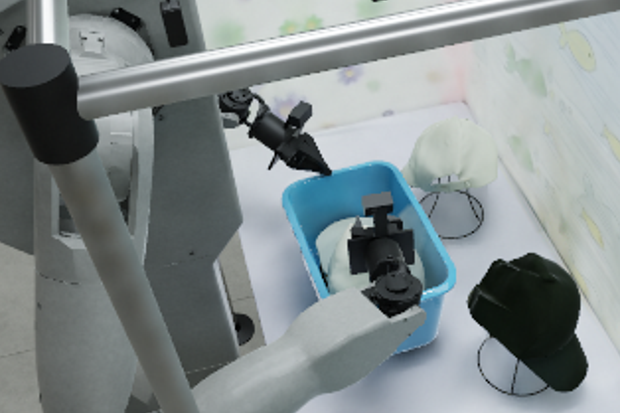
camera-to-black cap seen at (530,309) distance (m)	1.17
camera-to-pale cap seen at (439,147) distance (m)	1.40
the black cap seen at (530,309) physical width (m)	0.15
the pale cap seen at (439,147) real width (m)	0.16
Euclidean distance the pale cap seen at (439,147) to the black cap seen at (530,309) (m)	0.37
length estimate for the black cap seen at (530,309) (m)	0.21
